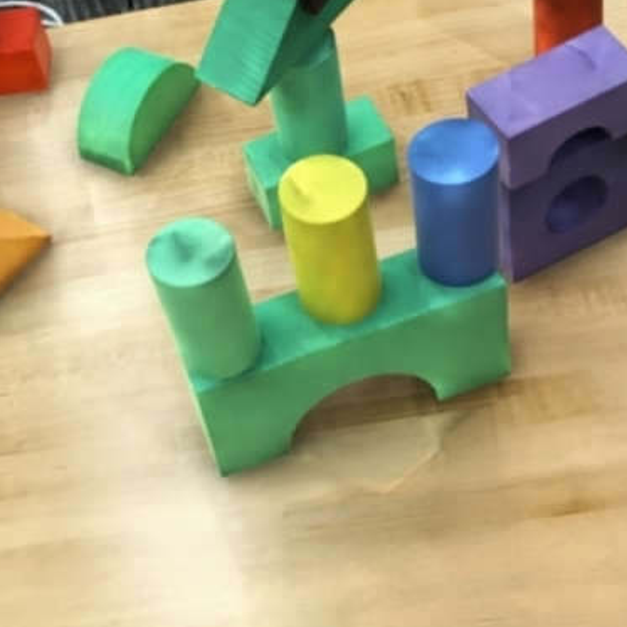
Of the large green arch block near 447,318 and the long red block near 19,34, nearest the camera position is the large green arch block.
From the viewpoint of this photo, the blue cylinder block near 466,236 is 69 cm away.
A string stretched from the long red block near 19,34 to the large green arch block near 447,318 would measure 34 cm.
